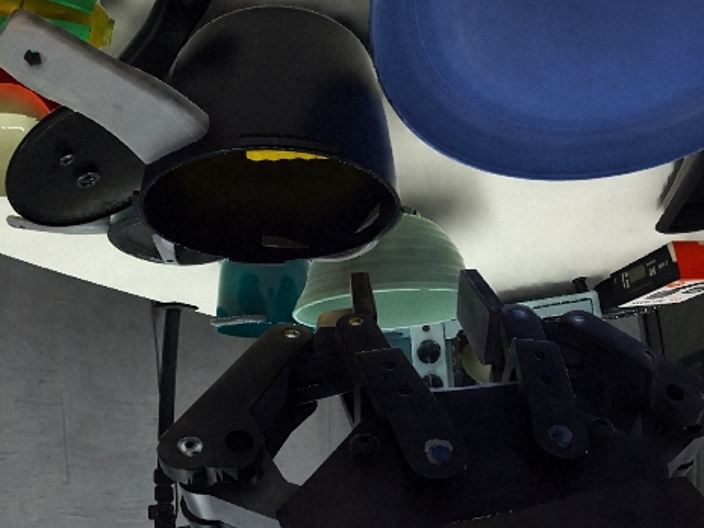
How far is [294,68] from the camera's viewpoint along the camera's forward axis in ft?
0.481

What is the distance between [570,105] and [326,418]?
1392 mm

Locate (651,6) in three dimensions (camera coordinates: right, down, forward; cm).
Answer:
(14.2, -12.1, 14.6)

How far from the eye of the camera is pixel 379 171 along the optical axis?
15.5cm

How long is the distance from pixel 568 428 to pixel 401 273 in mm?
232

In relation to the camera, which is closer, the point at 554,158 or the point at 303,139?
the point at 303,139

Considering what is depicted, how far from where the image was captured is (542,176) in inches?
10.04

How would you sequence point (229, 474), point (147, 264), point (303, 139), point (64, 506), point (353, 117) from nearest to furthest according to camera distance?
point (229, 474) → point (303, 139) → point (353, 117) → point (147, 264) → point (64, 506)

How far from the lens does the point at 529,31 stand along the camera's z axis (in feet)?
0.566

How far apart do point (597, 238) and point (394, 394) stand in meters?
0.491

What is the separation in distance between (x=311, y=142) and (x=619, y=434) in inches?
4.67

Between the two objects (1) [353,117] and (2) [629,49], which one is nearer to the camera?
(1) [353,117]

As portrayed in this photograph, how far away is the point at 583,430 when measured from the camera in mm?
75

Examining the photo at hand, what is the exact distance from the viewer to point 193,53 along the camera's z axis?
15.9 cm

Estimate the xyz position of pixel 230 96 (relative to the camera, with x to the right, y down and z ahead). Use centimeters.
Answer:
(-4.2, -5.8, 13.9)

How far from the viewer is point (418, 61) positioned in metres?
0.189

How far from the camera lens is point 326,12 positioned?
17.4 cm
